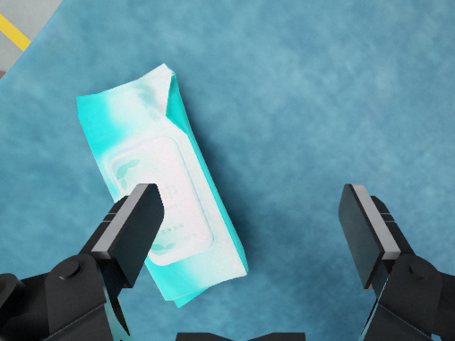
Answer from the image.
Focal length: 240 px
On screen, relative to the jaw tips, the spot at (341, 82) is higher.
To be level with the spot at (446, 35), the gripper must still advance 155 millimetres.
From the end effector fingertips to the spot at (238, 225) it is 139 millimetres.
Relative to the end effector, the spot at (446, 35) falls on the right.
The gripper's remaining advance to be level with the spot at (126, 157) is 66 millimetres.
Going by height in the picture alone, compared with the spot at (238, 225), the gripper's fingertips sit higher.
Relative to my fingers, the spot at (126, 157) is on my left.
